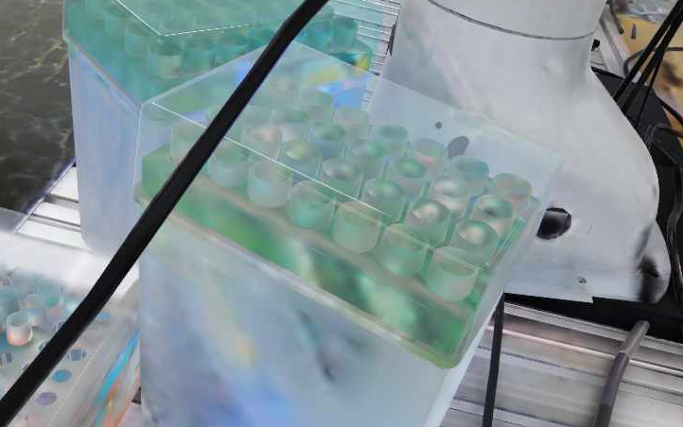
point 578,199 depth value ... 406 mm.
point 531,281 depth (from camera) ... 415 mm.
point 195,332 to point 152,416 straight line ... 71 mm.
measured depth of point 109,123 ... 322 mm.
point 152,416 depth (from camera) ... 318 mm.
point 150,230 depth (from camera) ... 144 mm.
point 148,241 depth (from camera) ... 144 mm.
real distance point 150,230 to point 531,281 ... 311 mm.
